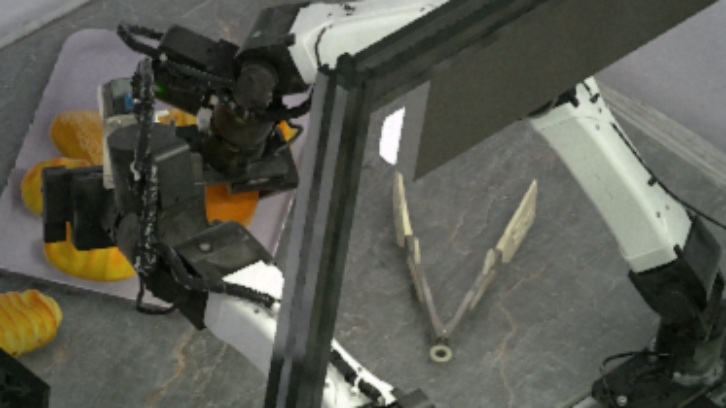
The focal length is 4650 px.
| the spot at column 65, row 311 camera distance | 4.38 m |
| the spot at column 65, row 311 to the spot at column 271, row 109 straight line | 0.28 m |
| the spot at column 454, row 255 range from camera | 4.51 m |
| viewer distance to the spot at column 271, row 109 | 4.32 m |
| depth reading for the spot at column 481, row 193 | 4.58 m |
